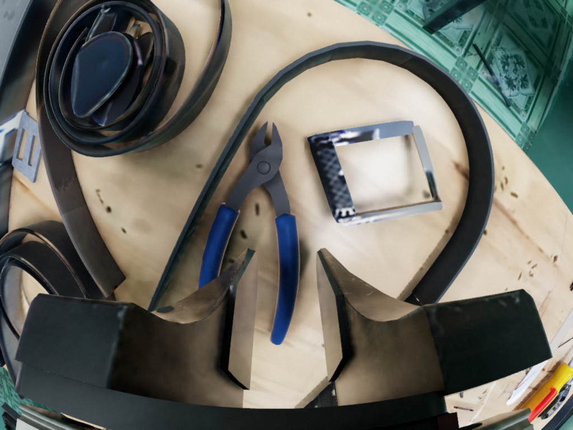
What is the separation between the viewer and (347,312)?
81 mm

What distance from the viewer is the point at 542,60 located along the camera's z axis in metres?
0.590

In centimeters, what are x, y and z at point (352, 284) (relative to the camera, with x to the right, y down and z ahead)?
(2.2, 2.3, 9.3)

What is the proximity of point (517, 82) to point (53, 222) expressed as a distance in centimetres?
104.1

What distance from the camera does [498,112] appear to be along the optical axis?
64.4 centimetres

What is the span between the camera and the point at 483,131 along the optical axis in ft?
0.413

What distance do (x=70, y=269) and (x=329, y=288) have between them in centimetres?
14.9

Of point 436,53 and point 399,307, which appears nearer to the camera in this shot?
point 399,307

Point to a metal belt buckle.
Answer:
(341,199)

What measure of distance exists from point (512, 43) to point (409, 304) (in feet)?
3.233

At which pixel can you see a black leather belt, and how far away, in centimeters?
(437, 271), 16.0 centimeters

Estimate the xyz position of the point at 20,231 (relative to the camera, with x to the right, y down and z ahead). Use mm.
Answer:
(-170, 11, 133)

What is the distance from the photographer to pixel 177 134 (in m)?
0.144

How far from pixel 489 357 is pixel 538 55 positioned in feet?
3.577

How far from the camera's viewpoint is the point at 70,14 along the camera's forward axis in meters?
0.116

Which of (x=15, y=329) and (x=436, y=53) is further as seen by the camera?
(x=436, y=53)

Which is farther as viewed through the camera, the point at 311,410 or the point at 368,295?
the point at 368,295

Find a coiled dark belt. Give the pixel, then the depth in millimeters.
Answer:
[56,94], 119 millimeters

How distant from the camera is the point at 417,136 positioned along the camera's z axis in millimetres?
138

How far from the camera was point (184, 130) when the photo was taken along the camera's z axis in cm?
14.7

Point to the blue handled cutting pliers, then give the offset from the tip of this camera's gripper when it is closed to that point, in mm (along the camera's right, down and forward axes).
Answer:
(260,159), offset (-12, -43, 0)
